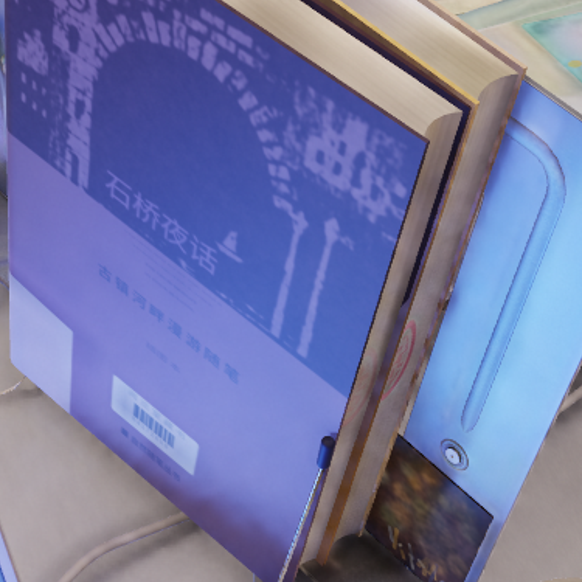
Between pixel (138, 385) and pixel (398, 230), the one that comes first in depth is pixel (398, 230).
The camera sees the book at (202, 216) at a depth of 39.3 cm.
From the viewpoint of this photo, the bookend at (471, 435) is 42.7 cm away.
